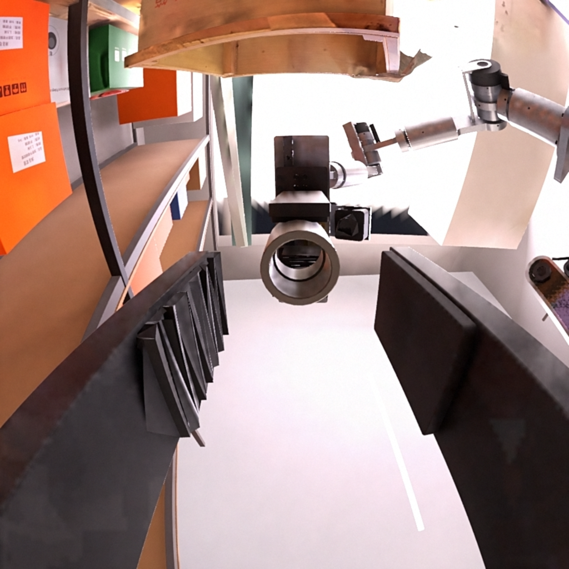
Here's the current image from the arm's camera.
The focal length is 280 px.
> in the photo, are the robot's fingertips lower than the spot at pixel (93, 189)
yes
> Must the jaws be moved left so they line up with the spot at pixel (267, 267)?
yes
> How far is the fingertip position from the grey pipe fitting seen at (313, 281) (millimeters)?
44
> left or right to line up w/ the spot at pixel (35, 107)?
left
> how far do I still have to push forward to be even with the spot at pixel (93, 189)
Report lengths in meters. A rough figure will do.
0.27
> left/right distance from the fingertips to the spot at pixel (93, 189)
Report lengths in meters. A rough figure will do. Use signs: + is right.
-0.29
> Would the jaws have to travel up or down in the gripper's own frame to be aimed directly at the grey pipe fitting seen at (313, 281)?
down
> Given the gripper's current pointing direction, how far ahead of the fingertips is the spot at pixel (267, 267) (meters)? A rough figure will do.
0.03
